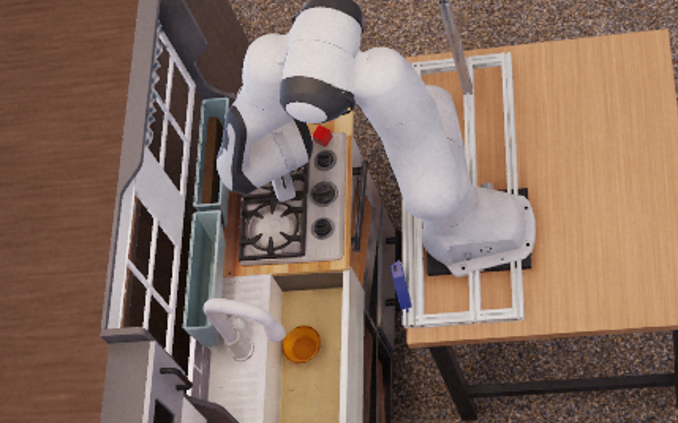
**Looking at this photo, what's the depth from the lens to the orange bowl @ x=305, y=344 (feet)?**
9.1

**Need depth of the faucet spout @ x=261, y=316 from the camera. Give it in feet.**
8.1

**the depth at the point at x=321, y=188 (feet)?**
9.2

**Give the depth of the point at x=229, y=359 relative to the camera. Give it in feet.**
8.9

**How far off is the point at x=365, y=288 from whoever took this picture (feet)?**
9.9

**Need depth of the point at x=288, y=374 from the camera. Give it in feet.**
9.1

